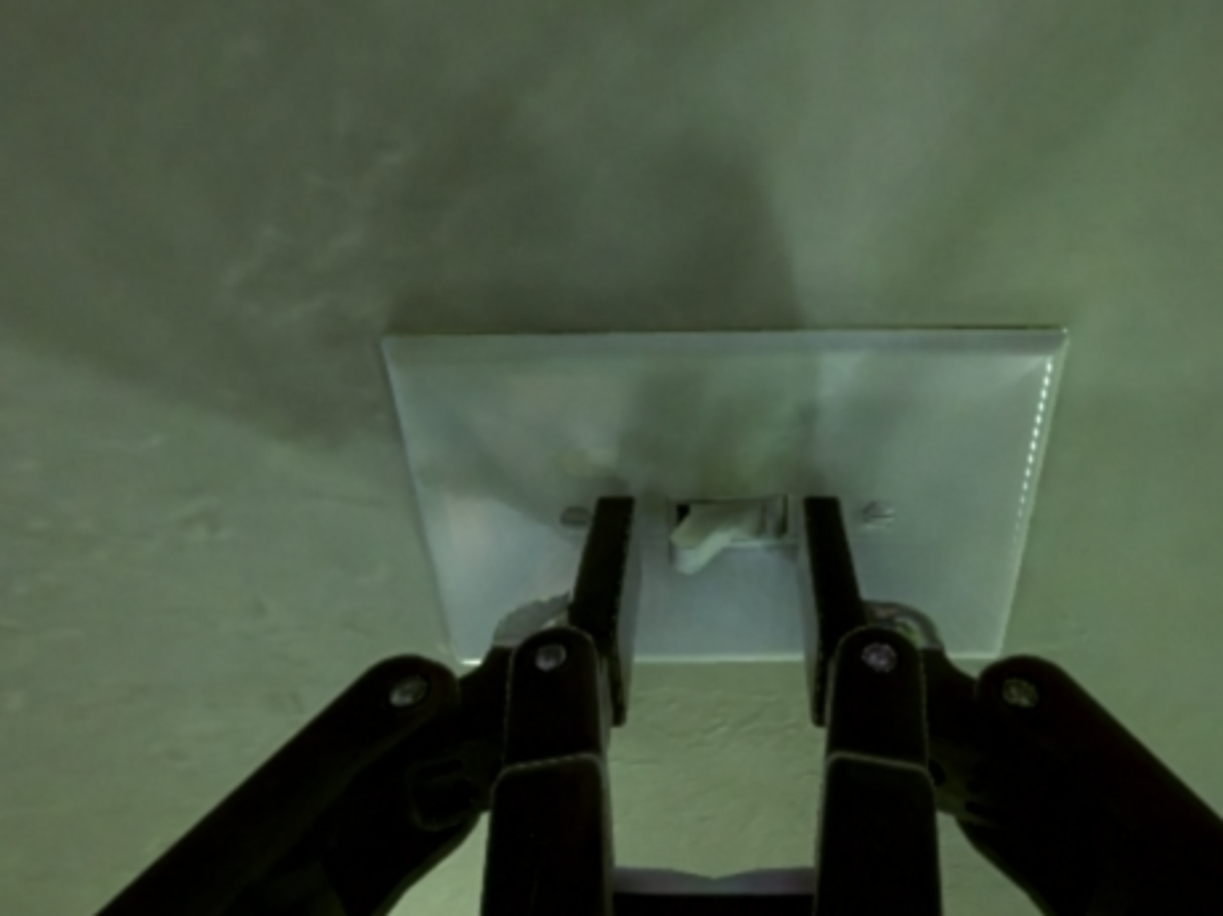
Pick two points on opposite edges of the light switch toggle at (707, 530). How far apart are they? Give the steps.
Actual size ≈ 1.9 cm
Edge pixels: (668, 556), (750, 504)
Size in the image = √((750 - 668)² + (556 - 504)²) = 97 px
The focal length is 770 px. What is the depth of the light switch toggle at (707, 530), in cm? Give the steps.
Depth = focal length · actual size / size in the image = 770 · 1.9 / 97 = 15.1 cm
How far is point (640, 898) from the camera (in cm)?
8.1
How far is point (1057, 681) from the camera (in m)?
0.104
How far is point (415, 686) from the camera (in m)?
0.102
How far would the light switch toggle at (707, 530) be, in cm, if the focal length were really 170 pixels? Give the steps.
Depth = focal length · actual size / size in the image = 170 · 1.9 / 97 = 3.3 cm
